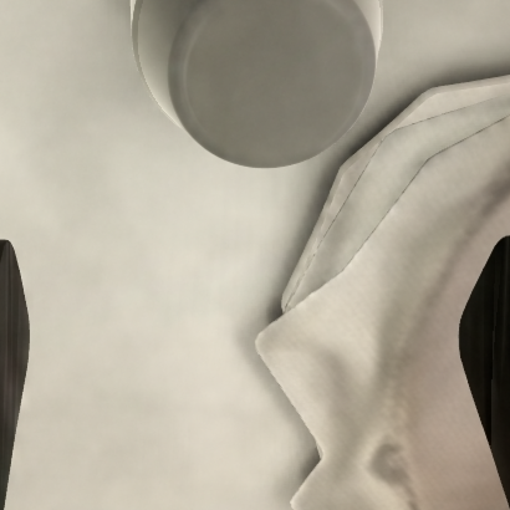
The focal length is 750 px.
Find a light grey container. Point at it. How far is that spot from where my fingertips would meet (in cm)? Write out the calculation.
Where the fingertips would meet: at (247, 253), depth ≈ 9.2 cm
Light grey container: at (230, 41), depth ≈ 9.7 cm
Forward = object depth - fingertip depth = 9.7 - 9.2 = 0.5 cm
Right of the fingertips ≈ -0.2 cm
Down from the fingertips ≈ -2.7 cm
Straight-line distance = sqrt(forward^2 + right^2 + down^2) = sqrt(0.5^2 + (-0.2)^2 + (-2.7)^2) = 2.8 cm
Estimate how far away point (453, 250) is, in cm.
18.3
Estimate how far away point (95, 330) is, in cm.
20.9
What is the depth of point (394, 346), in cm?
19.8
